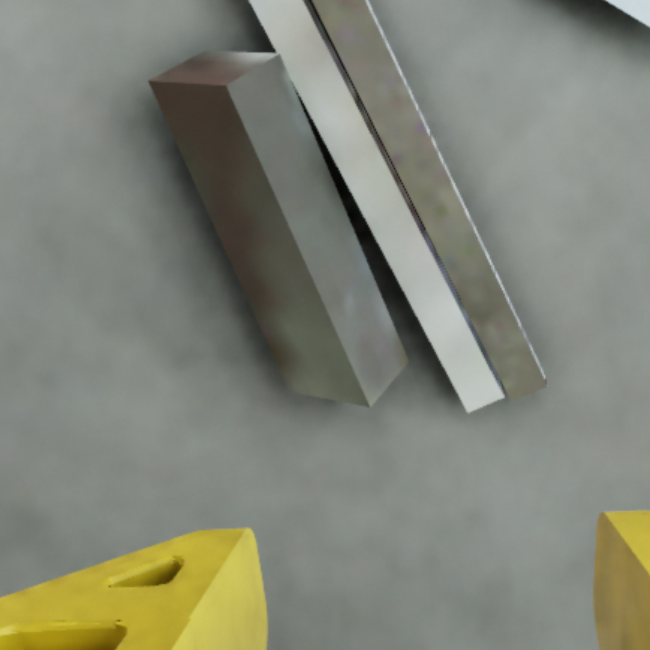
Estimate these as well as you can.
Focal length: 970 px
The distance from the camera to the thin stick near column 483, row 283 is 160 mm.
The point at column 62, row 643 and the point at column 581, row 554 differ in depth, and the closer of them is the point at column 62, row 643.
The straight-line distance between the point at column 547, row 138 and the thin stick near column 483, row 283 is 26 mm.
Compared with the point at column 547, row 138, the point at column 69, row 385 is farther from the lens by 24 mm.
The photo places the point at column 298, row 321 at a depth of 154 mm.
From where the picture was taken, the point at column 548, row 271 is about 165 mm away.
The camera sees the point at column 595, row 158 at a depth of 156 mm.
